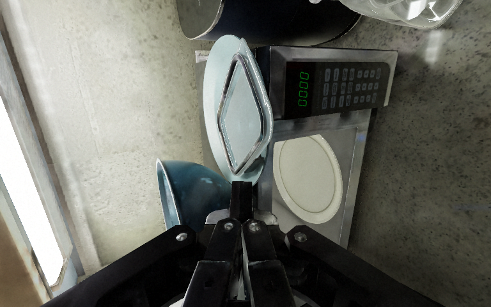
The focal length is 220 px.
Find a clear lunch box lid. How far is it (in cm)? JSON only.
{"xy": [243, 77], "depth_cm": 28.3}
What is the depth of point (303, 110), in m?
0.303
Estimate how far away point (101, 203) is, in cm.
56.2
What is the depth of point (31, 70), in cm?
43.7
